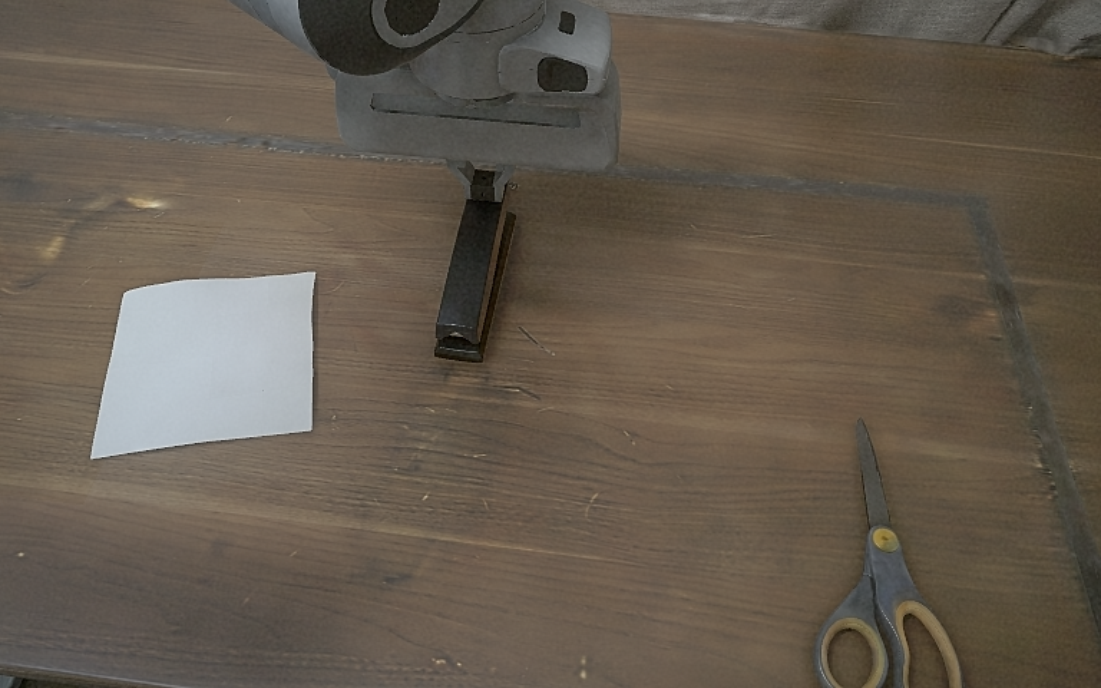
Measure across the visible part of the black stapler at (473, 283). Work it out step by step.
True size ≈ 12.9 cm
Edges: (455, 360), (493, 200)
Size in the image = √((493 - 455)² + (360 - 200)²) = 164 px
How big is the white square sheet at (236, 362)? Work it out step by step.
True size ≈ 14.8 cm
Edges: (107, 371), (312, 358)
Size in the image = √((312 - 107)² + (371 - 358)²) = 205 px
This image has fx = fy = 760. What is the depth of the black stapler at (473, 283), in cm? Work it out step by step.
Distance = focal length · true size / size in the image = 760 · 12.9 / 164 = 59.8 cm
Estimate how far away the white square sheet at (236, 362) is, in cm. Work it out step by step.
Distance = focal length · true size / size in the image = 760 · 14.8 / 205 = 54.9 cm
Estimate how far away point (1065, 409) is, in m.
0.562
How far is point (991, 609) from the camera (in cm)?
47.5
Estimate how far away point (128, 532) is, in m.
0.492
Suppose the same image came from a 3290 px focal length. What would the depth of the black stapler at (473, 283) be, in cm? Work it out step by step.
Distance = focal length · true size / size in the image = 3290 · 12.9 / 164 = 258.8 cm
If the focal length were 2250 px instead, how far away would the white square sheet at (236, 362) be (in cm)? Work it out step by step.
Distance = focal length · true size / size in the image = 2250 · 14.8 / 205 = 162.4 cm
